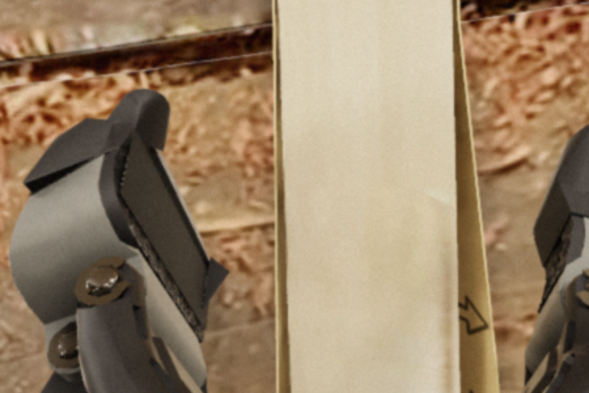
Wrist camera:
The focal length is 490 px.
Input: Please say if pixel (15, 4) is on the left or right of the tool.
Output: left
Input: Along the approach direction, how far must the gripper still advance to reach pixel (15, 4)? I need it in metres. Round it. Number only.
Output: 0.06
